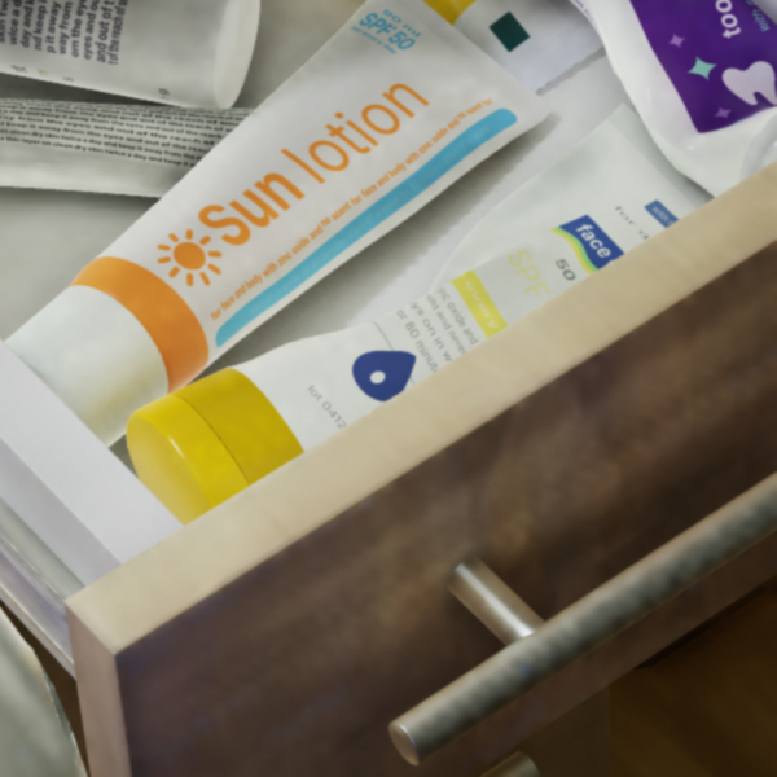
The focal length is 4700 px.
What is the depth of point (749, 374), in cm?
101.1
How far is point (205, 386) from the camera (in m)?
1.04
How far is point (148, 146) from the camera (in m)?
1.12
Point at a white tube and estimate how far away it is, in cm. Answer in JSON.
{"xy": [333, 158], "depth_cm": 109.5}
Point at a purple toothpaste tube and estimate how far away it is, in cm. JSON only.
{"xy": [685, 86], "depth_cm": 110.5}
